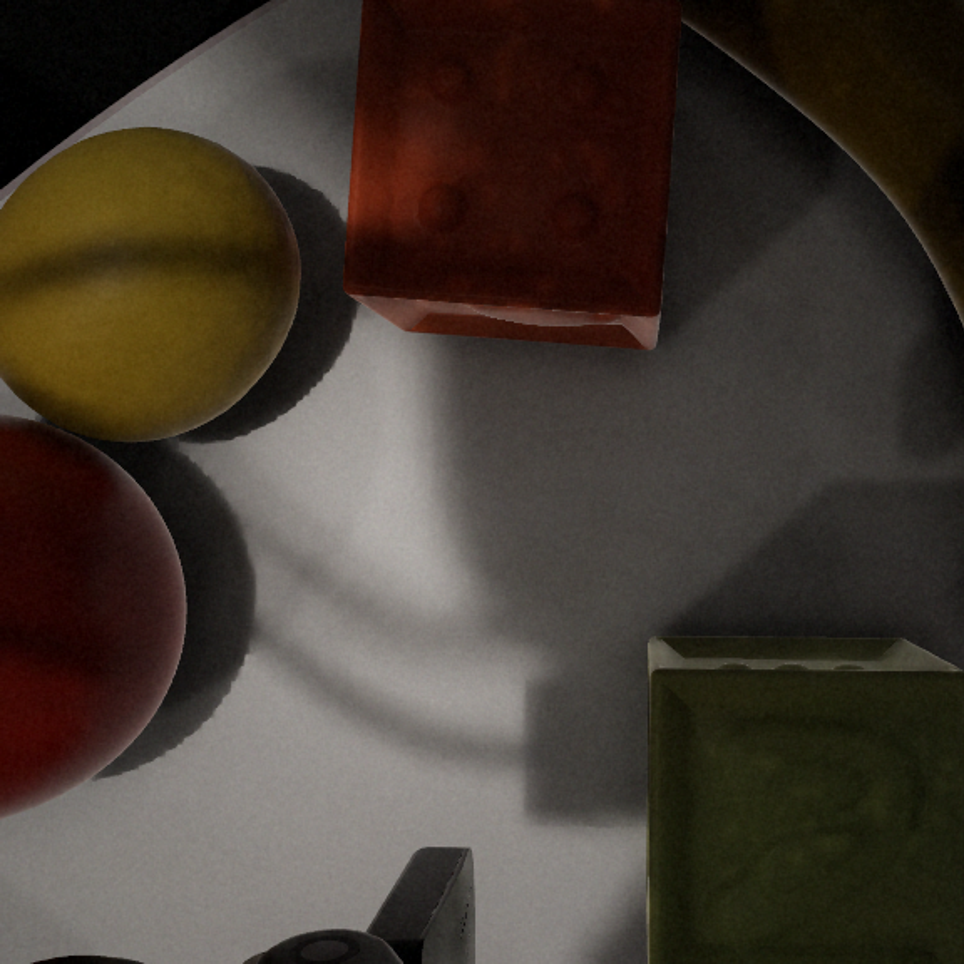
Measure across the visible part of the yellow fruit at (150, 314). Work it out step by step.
Physical span ≈ 5.6 cm
Edge pixels: (150, 127), (150, 440)
Apparent span = 440 − 127 = 313 px
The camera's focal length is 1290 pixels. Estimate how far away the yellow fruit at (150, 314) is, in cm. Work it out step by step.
Depth = focal length × physical span ÷ apparent span = 1290 × 5.6 ÷ 313 = 23.1 cm
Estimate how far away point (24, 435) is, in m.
0.23
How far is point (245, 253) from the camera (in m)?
0.23
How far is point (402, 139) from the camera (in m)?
0.22
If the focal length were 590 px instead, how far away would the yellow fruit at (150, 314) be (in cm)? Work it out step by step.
Depth = focal length × physical span ÷ apparent span = 590 × 5.6 ÷ 313 = 10.6 cm
